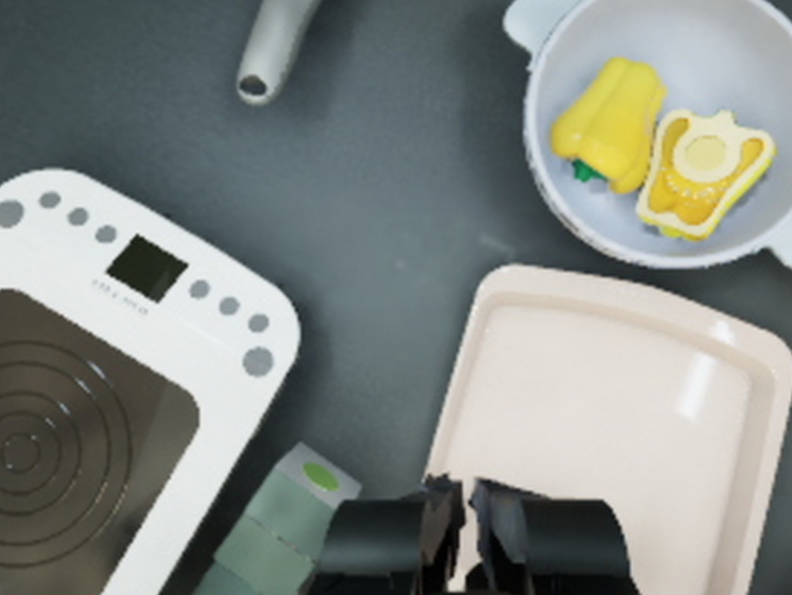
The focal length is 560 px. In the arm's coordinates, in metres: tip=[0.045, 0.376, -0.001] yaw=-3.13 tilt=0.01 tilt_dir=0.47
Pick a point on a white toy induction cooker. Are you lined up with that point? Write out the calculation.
White toy induction cooker: pixel (145, 400)
Where the gripper would land: (466, 431)
Gap right in the picture ≈ -0.134 m
Gap up in the picture ≈ 0.022 m
Picture right, in the arm's axes = (cos(yaw), sin(yaw)) = (cos(-3.13), sin(-3.13)) = (-1.000, -0.012)
Picture up, in the arm's axes = (-sin(yaw), cos(yaw)) = (0.012, -1.000)
Move = gap right · picture right + gap up · picture up = -0.134 · (-1.000, -0.012) + 0.022 · (0.012, -1.000) = (0.134, -0.020) m
Target = tip + move = (0.045, 0.376) + (0.134, -0.020) = (0.179, 0.356) m
Length of the move = √(0.134² + (-0.020)²) = 0.135 m
Lined up (within 0.02 m)? 0.135 ≥ 0.02, so no
